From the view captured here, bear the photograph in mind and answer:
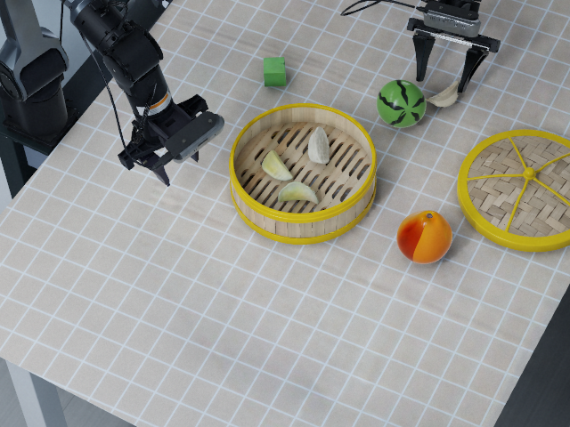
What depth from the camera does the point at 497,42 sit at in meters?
2.520

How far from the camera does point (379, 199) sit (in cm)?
247.4

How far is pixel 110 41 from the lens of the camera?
7.079 feet

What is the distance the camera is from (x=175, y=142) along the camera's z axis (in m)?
2.210

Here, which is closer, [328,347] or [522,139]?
[328,347]

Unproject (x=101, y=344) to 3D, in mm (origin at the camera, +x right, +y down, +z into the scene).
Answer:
(-259, 186, 2340)

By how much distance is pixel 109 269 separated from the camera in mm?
2416

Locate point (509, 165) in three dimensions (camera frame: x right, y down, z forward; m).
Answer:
(0.335, -0.072, 2.466)

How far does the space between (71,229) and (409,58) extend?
610 millimetres

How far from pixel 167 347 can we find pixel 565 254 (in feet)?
1.941

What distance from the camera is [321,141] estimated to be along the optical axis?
2.481m

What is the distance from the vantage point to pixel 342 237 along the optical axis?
243.5 centimetres

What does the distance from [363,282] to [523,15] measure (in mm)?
583

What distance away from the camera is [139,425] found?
89.00 inches

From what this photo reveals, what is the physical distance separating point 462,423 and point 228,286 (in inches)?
15.64

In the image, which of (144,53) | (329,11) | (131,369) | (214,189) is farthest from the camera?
(329,11)

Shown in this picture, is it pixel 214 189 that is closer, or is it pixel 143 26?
pixel 214 189
